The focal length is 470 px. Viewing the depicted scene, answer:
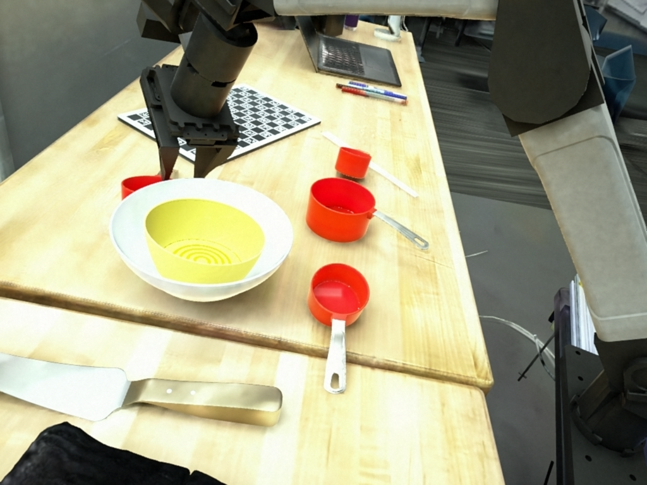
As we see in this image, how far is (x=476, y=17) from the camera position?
13.05 inches

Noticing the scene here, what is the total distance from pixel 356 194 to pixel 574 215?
0.331m

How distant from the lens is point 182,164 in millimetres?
693

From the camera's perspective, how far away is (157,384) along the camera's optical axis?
0.390m

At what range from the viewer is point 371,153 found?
0.847m

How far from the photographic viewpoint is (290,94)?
99.4 centimetres

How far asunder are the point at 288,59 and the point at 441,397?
0.967 meters

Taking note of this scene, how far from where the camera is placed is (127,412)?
38.2cm

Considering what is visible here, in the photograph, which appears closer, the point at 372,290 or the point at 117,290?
the point at 117,290

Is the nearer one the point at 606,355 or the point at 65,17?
the point at 606,355

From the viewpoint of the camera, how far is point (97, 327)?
440 mm

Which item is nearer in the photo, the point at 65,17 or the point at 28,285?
the point at 28,285

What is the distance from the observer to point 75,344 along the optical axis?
42.1cm

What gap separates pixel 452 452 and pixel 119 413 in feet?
0.918

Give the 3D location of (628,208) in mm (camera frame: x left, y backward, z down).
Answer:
(-226, -351, -25)

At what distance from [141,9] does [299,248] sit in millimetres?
316

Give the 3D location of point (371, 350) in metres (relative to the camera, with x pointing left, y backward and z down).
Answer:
(-0.049, -0.482, 0.110)

